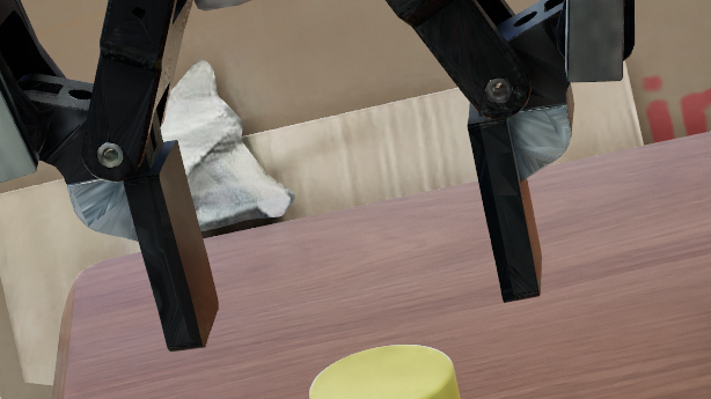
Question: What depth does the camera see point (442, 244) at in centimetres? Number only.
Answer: 65.3

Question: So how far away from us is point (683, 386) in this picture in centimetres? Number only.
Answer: 54.0

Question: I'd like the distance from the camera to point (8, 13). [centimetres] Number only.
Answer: 41.9

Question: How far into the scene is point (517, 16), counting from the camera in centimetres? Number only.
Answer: 41.1

